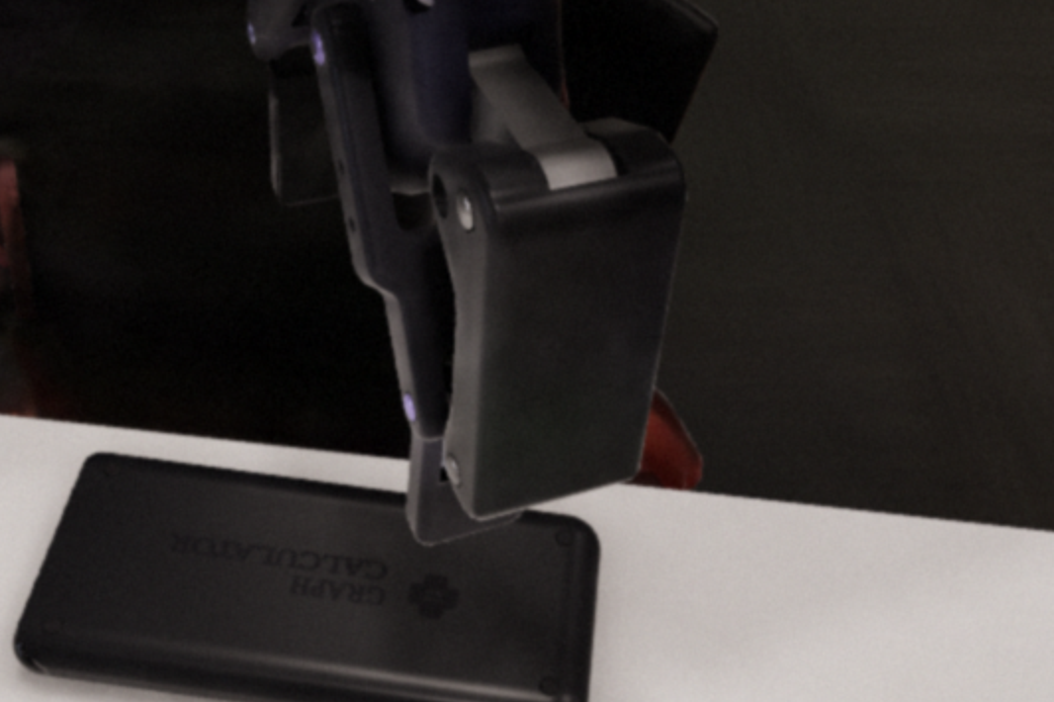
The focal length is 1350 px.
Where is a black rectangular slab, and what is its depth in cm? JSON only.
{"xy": [414, 639], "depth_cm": 45.0}
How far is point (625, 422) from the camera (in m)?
0.192
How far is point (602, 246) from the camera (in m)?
0.168
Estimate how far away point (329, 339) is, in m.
0.571
